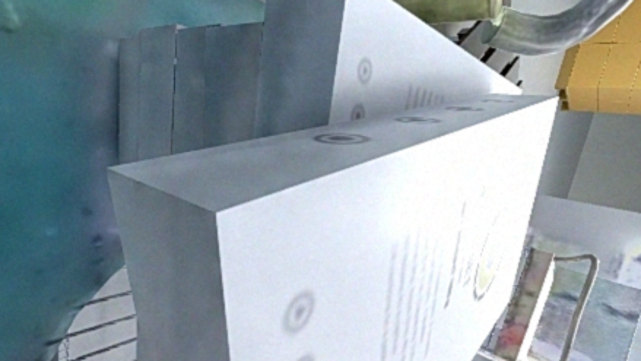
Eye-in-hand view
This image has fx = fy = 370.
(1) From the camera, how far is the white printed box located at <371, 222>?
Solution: about 0.066 m
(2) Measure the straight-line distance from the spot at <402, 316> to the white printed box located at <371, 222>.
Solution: about 0.035 m
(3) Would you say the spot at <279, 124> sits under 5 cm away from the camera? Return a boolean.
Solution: false
